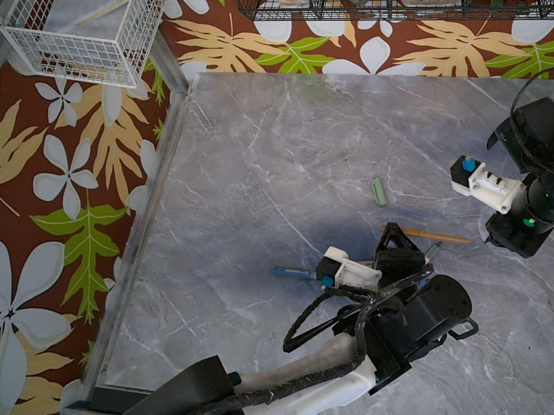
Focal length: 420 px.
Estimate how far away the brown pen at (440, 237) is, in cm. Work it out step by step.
Actual size ≈ 7.6 cm
Edge pixels: (419, 234), (469, 241)
Size in the image = √((469 - 419)² + (241 - 234)²) = 50 px
Depth = focal length · actual size / size in the image = 420 · 7.6 / 50 = 63.8 cm
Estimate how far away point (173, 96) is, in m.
1.044
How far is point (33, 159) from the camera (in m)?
0.626
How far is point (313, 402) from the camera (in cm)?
35.5
